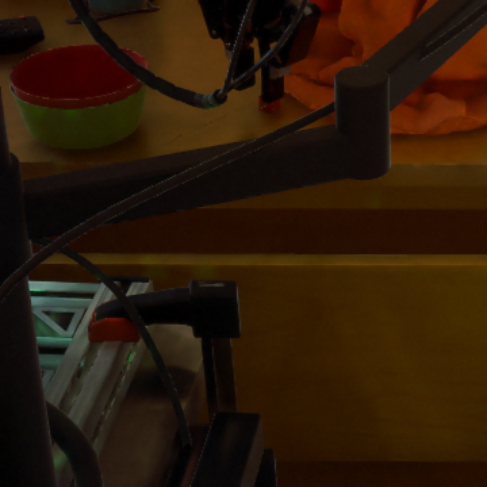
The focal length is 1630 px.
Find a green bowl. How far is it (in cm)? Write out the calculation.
Pixel: (80, 121)
Edges: (21, 116), (141, 117)
Size in pixels = sqrt((141 - 21)**2 + (117 - 116)**2) = 120 px
Actual size ~ 10.2 cm
Distance from the camera = focal length * actual size / size in pixels = 1630 * 10.2 / 120 = 138.6 cm
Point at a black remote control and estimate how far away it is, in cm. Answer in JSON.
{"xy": [30, 35], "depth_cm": 157.7}
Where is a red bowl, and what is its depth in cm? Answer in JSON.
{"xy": [95, 87], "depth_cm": 148.2}
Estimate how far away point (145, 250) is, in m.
1.694
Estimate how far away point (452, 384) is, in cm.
139.6
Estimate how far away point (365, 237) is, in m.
1.720
